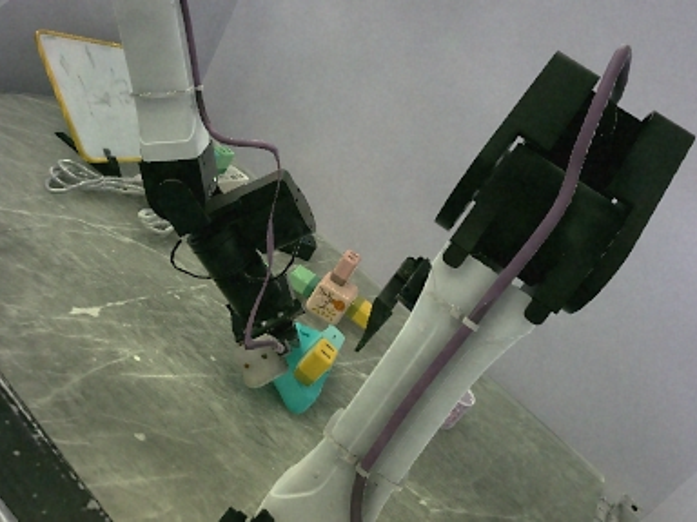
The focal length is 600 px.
- farther target (the yellow plug at (305,370), the pink plug at (349,260)): The pink plug
- the pink cube socket at (329,310) camera depth: 91.5 cm
- farther of the surface at (175,145) and the surface at (460,312): The surface at (175,145)
- the surface at (638,234) distance from lens: 30.0 cm
- sensor-to-surface at (590,249) distance: 29.8 cm
